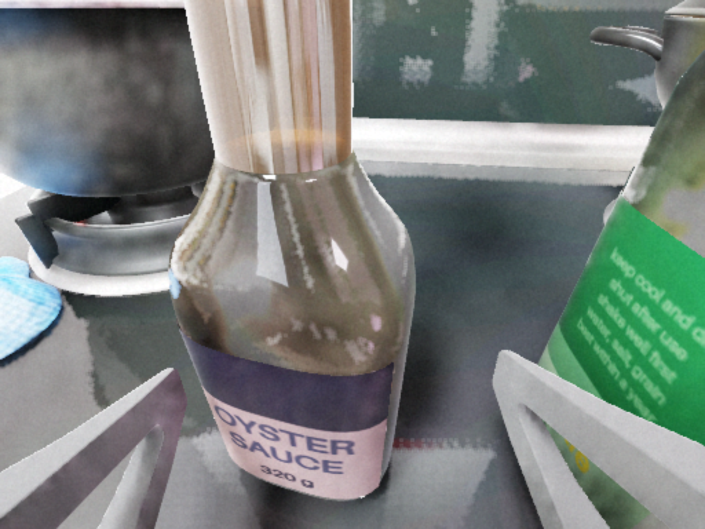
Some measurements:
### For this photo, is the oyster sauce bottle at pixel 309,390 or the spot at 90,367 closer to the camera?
the oyster sauce bottle at pixel 309,390

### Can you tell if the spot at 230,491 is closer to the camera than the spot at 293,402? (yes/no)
no

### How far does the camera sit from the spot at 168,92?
roughly 0.186 m

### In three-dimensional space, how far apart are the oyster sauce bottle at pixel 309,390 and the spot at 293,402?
roughly 0.009 m

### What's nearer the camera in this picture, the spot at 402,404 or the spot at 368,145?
the spot at 402,404

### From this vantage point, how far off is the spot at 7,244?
roughly 0.291 m

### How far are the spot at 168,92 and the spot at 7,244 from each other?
roughly 0.227 m

